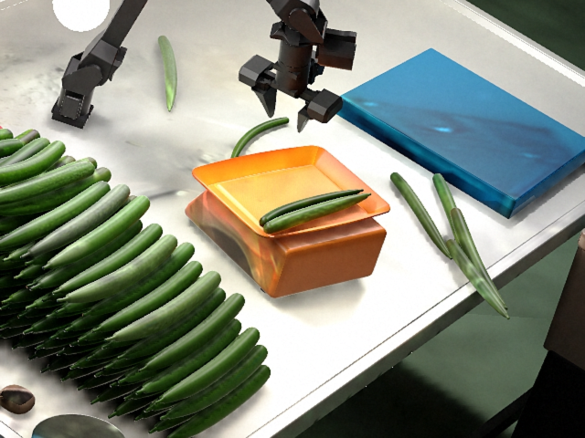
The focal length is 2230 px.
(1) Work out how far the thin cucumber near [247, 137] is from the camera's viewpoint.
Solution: 4.1m
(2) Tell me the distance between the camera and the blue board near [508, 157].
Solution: 4.2m
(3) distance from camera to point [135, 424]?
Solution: 3.3m
